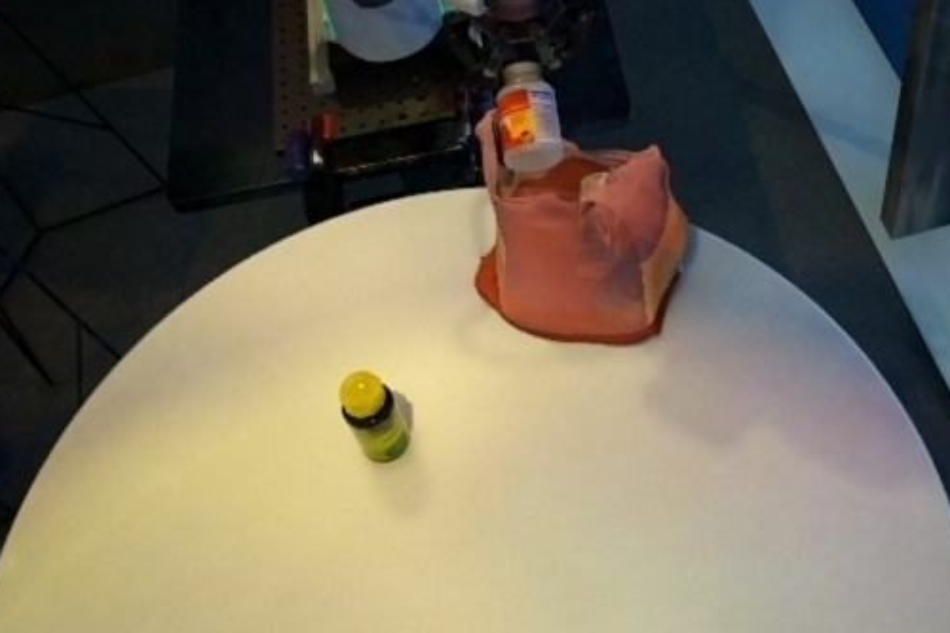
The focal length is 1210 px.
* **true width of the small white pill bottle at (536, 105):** 0.055 m
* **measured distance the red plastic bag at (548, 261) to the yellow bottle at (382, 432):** 0.226 m
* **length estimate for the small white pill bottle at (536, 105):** 0.093 m
